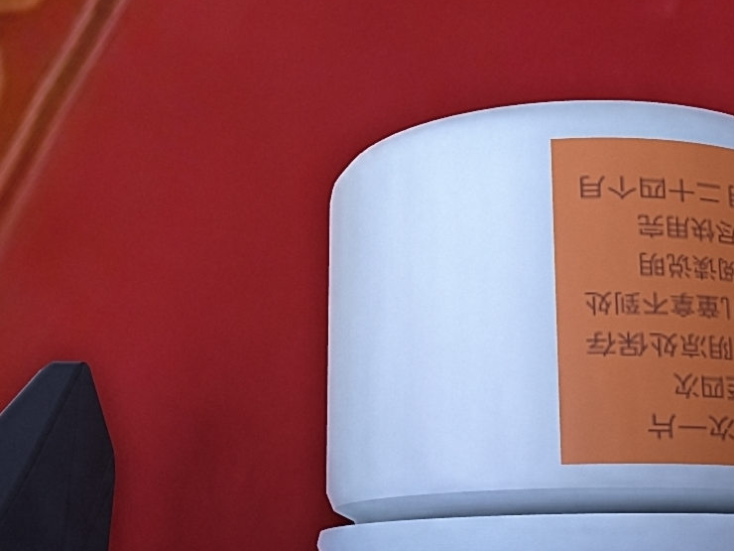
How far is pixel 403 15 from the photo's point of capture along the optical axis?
0.460 ft

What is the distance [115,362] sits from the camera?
0.13 metres

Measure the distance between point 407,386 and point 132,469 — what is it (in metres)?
0.05

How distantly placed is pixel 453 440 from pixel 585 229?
1.7cm

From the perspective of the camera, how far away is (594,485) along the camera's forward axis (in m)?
0.09

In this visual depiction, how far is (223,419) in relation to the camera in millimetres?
131

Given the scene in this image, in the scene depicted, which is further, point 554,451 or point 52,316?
point 52,316

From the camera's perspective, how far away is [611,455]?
86 mm

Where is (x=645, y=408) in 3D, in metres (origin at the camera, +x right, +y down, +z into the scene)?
(0.019, 0.009, 0.087)

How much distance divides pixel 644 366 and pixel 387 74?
60 mm

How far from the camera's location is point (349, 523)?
0.13 metres

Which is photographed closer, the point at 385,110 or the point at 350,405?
the point at 350,405

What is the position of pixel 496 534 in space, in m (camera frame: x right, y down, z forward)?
(0.009, 0.017, 0.086)

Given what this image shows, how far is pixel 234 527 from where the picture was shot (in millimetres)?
128

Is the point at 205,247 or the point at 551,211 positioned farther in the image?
the point at 205,247

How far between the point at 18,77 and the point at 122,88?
0.01m

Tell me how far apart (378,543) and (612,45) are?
2.66 inches

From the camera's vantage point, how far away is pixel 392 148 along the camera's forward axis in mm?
99

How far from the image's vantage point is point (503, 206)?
0.09 metres

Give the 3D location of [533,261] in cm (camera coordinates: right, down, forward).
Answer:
(1.2, -0.1, 9.1)

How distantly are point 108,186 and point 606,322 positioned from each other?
6.6 cm
